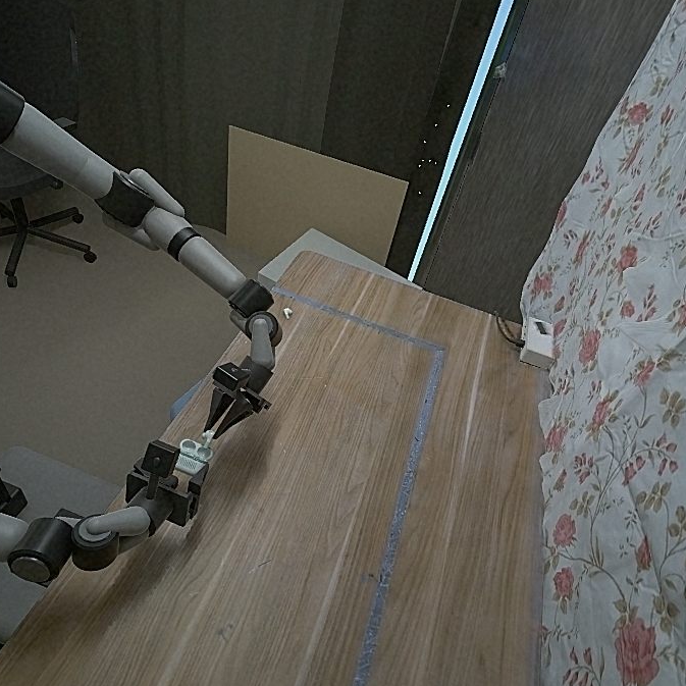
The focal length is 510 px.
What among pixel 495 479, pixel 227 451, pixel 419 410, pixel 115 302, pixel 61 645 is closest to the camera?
pixel 61 645

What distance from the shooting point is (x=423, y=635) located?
79.7cm

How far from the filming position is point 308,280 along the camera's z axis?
4.566 ft

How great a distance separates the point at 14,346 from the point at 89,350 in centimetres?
28.8

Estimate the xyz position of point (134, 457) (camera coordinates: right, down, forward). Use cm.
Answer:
(-76.5, 41.8, 187.9)

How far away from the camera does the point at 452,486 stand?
100.4cm

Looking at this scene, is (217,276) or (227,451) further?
(227,451)

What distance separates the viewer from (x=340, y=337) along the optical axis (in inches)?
49.34

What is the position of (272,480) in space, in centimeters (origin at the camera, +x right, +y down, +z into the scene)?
(-12.9, 25.4, 94.4)

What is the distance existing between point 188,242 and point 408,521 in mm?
637

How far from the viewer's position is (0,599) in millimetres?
1309

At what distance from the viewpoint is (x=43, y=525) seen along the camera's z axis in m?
0.657

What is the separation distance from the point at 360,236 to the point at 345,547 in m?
1.978

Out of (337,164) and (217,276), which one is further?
(337,164)

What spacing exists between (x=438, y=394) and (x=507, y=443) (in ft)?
0.594

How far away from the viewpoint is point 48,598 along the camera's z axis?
0.742 meters

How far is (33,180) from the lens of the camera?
218.4 centimetres

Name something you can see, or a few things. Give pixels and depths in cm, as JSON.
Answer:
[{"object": "white box", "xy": [536, 349], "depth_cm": 128.4}]
